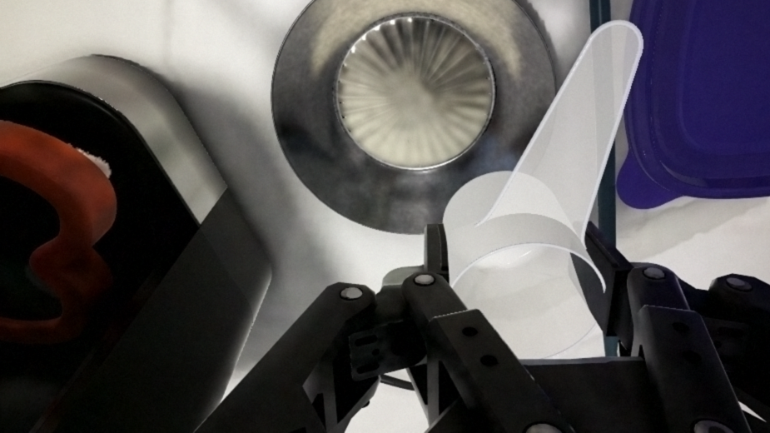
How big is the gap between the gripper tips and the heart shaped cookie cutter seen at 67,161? Close to 6.5 inches.
